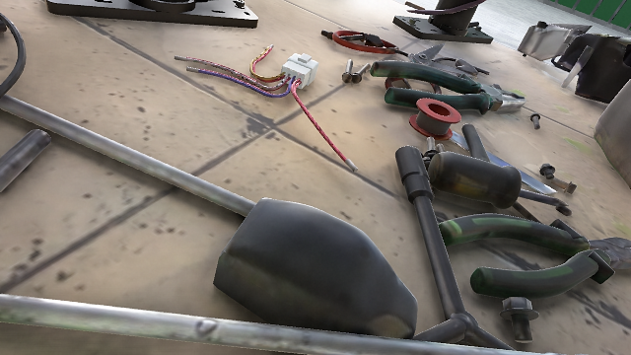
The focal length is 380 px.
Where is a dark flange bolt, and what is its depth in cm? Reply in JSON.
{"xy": [524, 315], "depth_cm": 18.6}
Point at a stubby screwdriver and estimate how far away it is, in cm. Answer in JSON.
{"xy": [470, 177], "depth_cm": 25.2}
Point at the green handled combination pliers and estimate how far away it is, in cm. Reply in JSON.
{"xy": [498, 97], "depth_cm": 41.8}
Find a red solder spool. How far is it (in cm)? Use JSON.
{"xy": [432, 115], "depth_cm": 32.1}
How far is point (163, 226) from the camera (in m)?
0.184
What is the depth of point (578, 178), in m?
0.347
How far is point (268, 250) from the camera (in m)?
0.153
